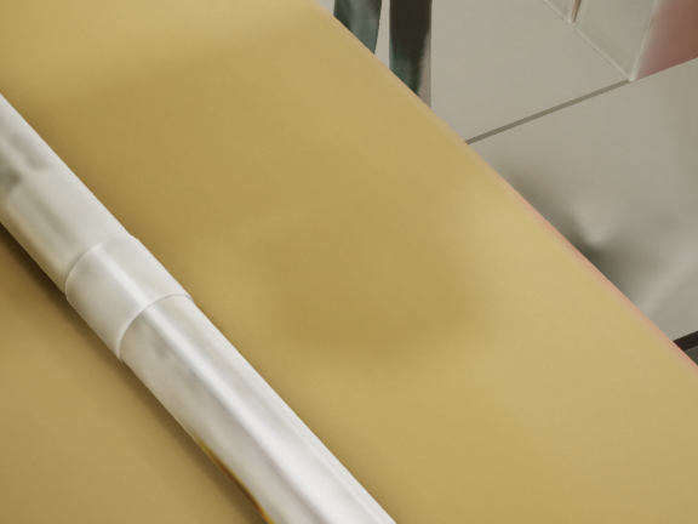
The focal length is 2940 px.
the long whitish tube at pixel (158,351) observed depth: 478 mm
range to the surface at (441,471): 486 mm
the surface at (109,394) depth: 486 mm
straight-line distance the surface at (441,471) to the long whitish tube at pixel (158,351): 51 mm
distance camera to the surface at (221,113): 542 mm
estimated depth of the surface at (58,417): 480 mm
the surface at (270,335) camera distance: 503 mm
